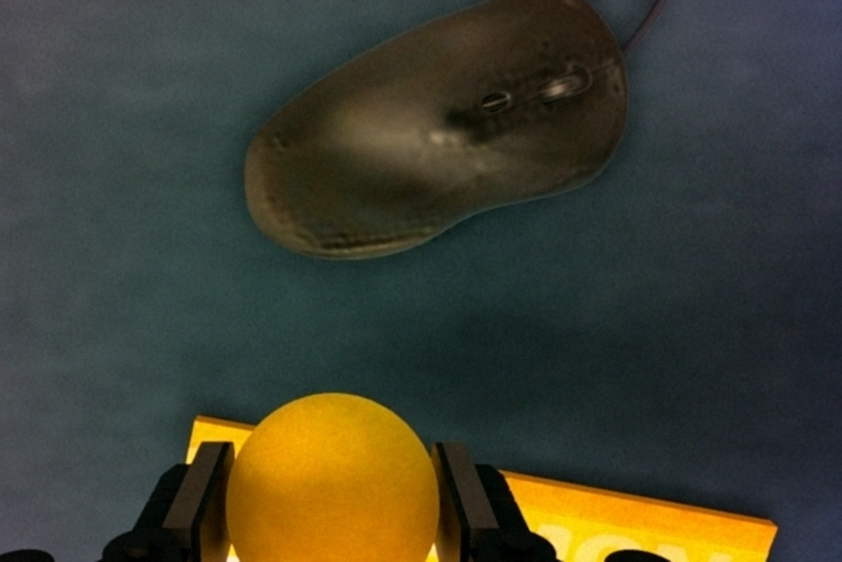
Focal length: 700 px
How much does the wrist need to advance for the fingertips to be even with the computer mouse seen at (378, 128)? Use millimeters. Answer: Approx. 51 millimeters.
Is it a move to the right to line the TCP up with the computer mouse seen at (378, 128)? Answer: Yes
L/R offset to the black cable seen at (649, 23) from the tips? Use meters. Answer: I'd say 0.094 meters right.
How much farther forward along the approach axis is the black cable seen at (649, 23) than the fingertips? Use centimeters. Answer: Around 8.1 centimeters forward.
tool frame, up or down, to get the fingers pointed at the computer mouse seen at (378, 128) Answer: Move up.
